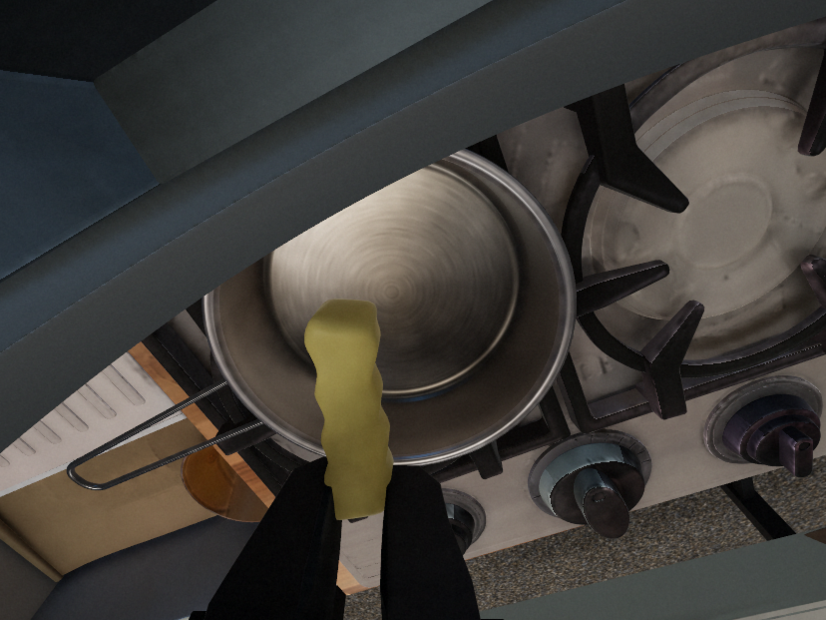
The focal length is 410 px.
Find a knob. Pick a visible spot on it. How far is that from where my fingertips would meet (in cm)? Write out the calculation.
Where the fingertips would meet: pixel (364, 486), depth: about 10.3 cm
Knob: pixel (747, 434), depth: about 17.4 cm
Forward = object depth - fingertip depth = 17.4 - 10.3 = 7.1 cm
Right of the fingertips: about 15.8 cm
Down from the fingertips: about 0.6 cm
Distance = sqrt(forward^2 + right^2 + down^2) = sqrt(7.1^2 + 15.8^2 + 0.6^2) = 17.3 cm
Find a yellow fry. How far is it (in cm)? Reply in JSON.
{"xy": [352, 381], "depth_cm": 7.6}
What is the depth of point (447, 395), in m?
0.148
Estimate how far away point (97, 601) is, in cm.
34.7
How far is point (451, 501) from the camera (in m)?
0.205
